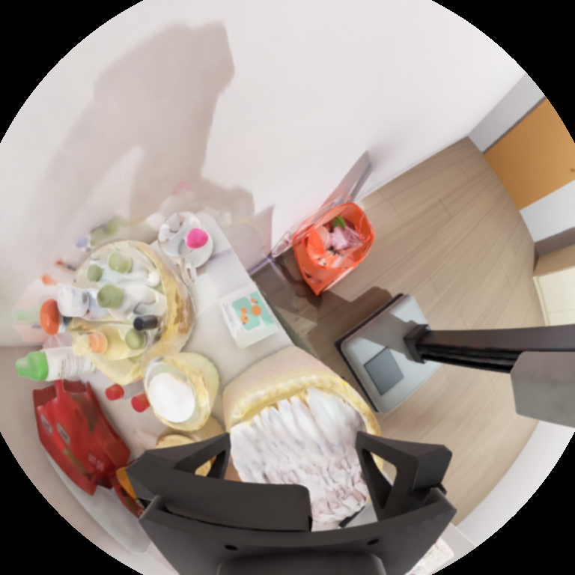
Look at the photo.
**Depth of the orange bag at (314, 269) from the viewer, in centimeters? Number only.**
97.9

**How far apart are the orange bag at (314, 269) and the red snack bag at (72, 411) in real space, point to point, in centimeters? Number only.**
95.9

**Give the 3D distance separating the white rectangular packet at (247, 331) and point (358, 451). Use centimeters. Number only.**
19.0

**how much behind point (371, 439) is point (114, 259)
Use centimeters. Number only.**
10.2

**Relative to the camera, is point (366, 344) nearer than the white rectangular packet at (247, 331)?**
No.

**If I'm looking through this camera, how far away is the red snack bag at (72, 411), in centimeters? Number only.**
20.4

